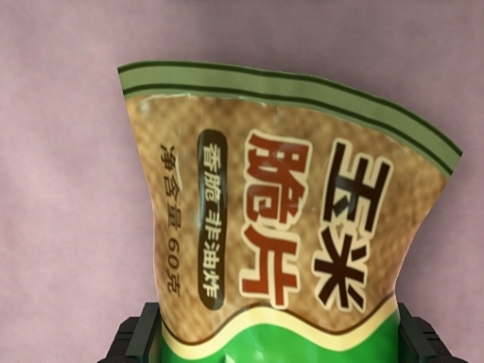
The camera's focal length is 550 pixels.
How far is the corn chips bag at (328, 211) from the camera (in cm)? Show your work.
Physical size: about 8.3 cm
Endpoints: (153, 211), (428, 211)
Size in the image = 428 - 153 = 275 px
Depth = focal length * physical size / size in the image = 550 * 8.3 / 275 = 16.6 cm
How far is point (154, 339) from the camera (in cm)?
16.6
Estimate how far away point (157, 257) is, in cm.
17.2
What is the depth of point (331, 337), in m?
0.160
